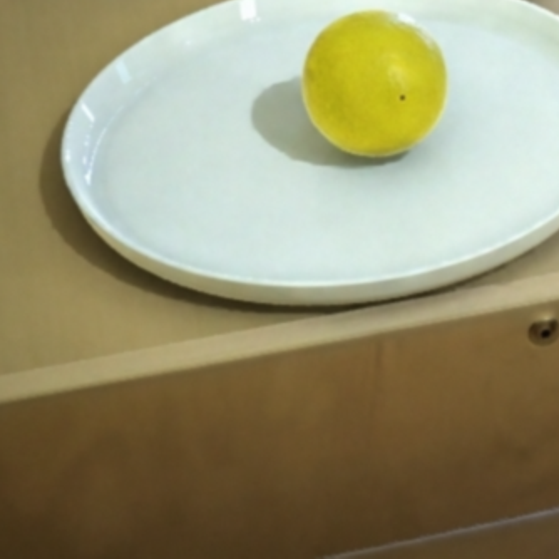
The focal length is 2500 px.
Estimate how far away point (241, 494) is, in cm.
109.2
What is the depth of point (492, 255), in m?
1.083
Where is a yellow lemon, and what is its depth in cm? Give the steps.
Location: (353, 61)
Opposite edges: (367, 10), (381, 155)
Size in the image = sqrt((381 - 367)^2 + (155 - 10)^2) = 146 px
Physical size ≈ 6.7 cm
Depth = focal length * physical size / size in the image = 2500 * 6.7 / 146 = 114.7 cm
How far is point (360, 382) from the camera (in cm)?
107.7
